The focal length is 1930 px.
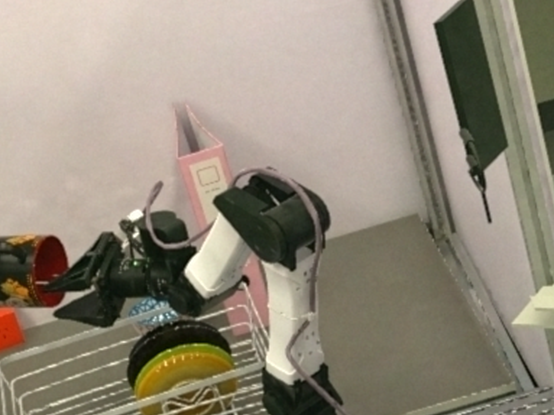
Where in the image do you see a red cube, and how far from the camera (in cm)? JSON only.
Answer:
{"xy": [3, 330], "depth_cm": 327.4}

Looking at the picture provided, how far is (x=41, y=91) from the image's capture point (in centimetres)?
321.2

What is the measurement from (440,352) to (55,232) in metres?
0.79

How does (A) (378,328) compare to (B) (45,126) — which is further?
(B) (45,126)

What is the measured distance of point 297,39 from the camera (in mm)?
3231

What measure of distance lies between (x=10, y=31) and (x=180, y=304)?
29.86 inches

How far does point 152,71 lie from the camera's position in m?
3.22

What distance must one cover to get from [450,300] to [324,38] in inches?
20.65

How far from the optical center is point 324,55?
324.6 cm

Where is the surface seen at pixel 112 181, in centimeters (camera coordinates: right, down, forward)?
(-28.1, -4.4, 328.0)

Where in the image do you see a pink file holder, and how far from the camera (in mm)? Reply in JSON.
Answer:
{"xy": [207, 174], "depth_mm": 2986}

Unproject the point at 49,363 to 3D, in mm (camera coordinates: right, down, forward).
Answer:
(-376, 259, 3182)

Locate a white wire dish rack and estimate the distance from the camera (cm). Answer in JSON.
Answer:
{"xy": [104, 330], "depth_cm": 296.7}

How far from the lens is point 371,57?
3.25 m

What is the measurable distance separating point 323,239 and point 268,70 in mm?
840

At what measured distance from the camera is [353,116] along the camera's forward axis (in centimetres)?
328.8

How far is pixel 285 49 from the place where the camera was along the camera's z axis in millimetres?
3235

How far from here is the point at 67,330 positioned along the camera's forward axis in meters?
3.29
